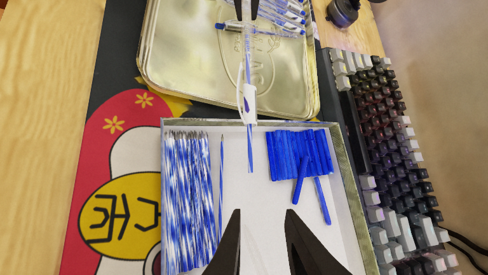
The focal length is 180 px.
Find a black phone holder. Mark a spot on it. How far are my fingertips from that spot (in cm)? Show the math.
Where the fingertips would meet: pixel (262, 217), depth ≈ 9.8 cm
Black phone holder: pixel (337, 13), depth ≈ 33.5 cm
Forward = object depth - fingertip depth = 33.5 - 9.8 = 23.7 cm
Right of the fingertips ≈ 15.9 cm
Down from the fingertips ≈ -26.6 cm
Distance = sqrt(forward^2 + right^2 + down^2) = sqrt(23.7^2 + 15.9^2 + (-26.6)^2) = 39.0 cm
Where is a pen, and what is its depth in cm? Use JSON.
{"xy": [250, 98], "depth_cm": 12.6}
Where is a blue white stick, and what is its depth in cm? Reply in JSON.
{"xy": [171, 183], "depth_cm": 15.6}
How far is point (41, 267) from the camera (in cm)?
12.4
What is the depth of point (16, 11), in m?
0.157
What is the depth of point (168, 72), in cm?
19.0
